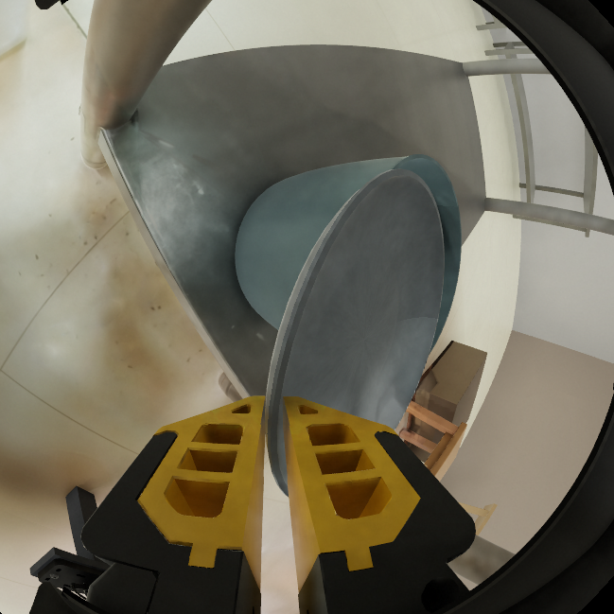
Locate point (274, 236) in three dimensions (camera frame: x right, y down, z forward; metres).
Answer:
(-0.022, -0.048, 0.197)

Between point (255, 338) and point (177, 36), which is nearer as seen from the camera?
point (177, 36)

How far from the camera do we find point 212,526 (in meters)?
0.034

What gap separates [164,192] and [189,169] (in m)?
0.029

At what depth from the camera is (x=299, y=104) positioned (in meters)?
0.255

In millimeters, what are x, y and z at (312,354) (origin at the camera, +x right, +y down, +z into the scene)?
(2, 20, 122)

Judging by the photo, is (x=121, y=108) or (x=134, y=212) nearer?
(x=121, y=108)

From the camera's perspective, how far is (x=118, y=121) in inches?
5.59

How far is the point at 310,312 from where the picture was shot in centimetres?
11.1

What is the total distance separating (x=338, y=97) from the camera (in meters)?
0.286

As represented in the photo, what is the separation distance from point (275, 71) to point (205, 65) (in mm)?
77

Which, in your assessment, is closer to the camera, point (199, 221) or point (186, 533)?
point (186, 533)

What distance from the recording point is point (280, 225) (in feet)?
0.638

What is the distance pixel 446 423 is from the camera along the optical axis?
1.006 m

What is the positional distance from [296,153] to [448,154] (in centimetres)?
43.6

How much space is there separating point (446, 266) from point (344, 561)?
0.288 metres

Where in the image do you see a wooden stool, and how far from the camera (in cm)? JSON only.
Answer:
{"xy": [454, 435], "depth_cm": 94.4}

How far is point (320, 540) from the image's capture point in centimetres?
3.3
